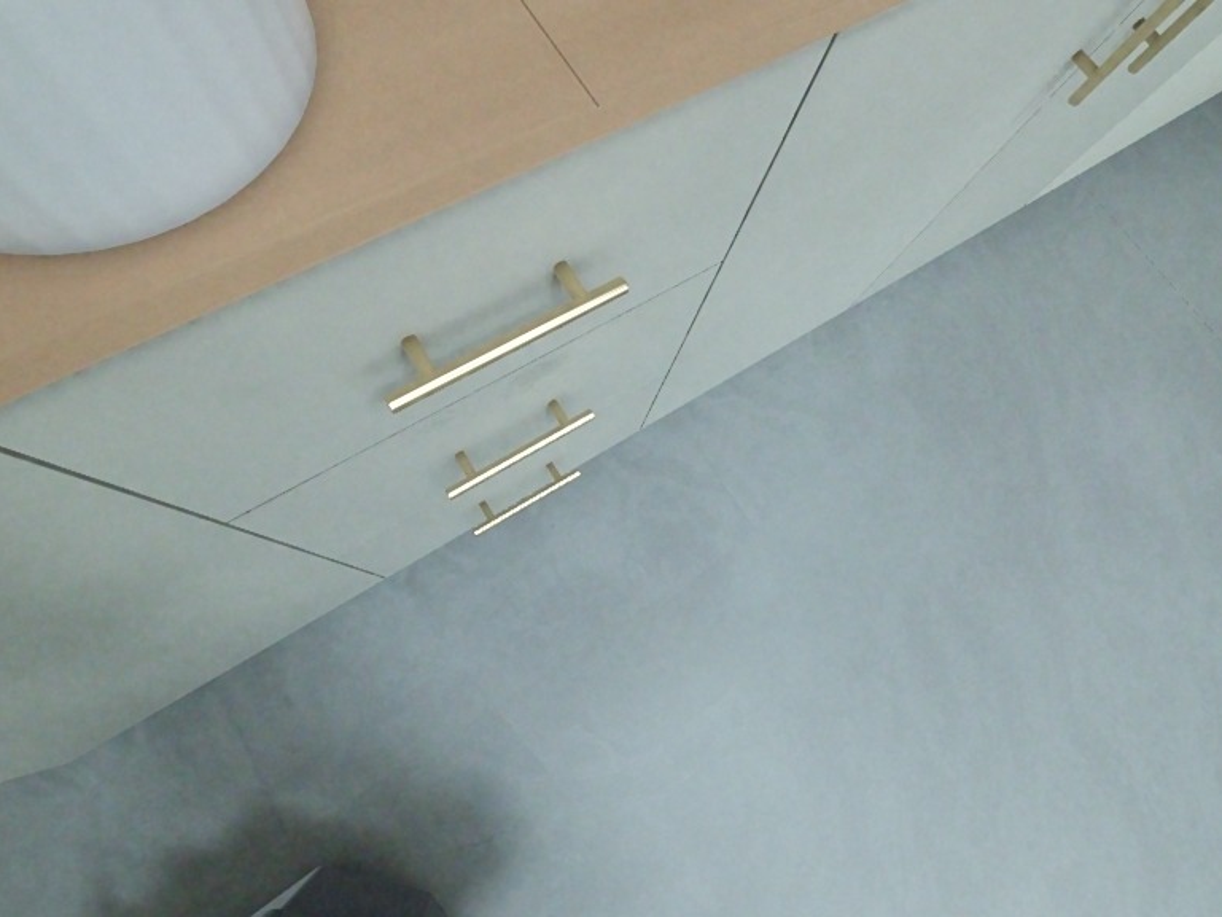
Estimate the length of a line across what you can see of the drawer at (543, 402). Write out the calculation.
Real size ≈ 40.1 cm
Opposite edges: (281, 541), (690, 325)
Size in the image = sqrt((690 - 281)^2 + (541 - 325)^2) = 463 px
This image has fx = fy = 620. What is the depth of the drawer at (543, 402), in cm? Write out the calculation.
Distance from the camera = focal length * real size / size in the image = 620 * 40.1 / 463 = 53.7 cm
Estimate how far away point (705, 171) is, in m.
0.353
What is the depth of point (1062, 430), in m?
1.109
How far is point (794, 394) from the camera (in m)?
1.075
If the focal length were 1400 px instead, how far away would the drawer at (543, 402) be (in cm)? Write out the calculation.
Distance from the camera = focal length * real size / size in the image = 1400 * 40.1 / 463 = 121.3 cm
